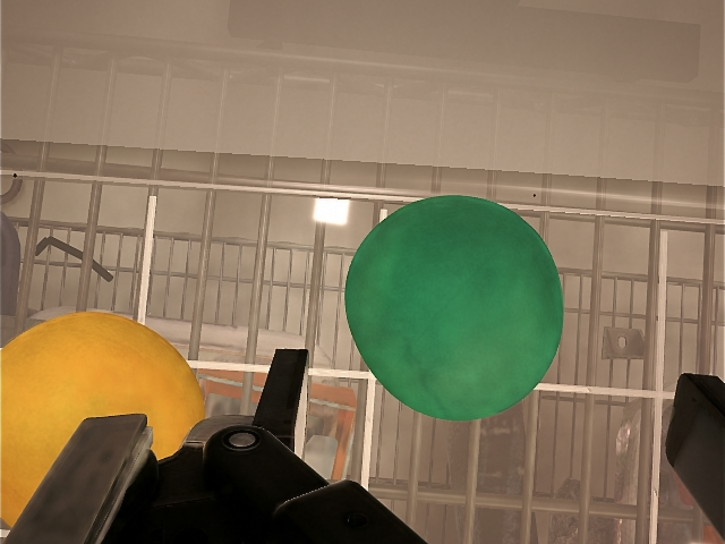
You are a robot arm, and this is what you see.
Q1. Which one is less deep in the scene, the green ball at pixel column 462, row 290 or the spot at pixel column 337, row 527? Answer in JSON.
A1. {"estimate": "spot at pixel column 337, row 527"}

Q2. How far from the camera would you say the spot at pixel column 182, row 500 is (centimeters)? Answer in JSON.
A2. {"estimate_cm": 10.9}

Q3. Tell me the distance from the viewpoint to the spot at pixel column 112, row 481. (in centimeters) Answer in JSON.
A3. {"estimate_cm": 9.6}

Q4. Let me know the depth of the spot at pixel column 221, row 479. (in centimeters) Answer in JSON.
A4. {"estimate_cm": 10.8}

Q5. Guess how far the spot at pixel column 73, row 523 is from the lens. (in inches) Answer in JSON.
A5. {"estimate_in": 3.4}

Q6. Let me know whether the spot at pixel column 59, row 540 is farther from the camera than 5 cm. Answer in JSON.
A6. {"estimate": true}

